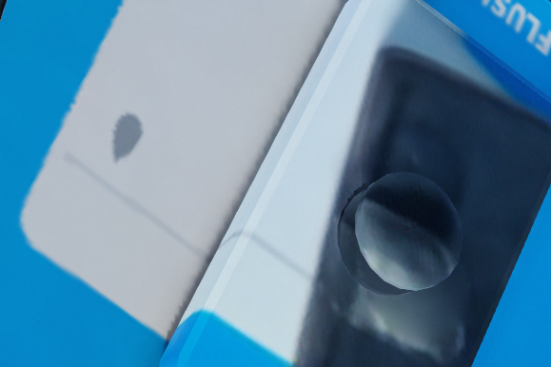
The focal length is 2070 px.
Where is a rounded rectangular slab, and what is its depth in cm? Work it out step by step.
Pixel: (325, 245)
Edge pixels: (249, 188), (493, 314)
Size in the image = √((493 − 249)² + (314 − 188)²) = 275 px
True size ≈ 9.3 cm
Distance from the camera = focal length × true size / size in the image = 2070 × 9.3 / 275 = 70.0 cm
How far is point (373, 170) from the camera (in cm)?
66.5
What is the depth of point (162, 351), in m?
0.632
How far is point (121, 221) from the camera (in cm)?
63.6
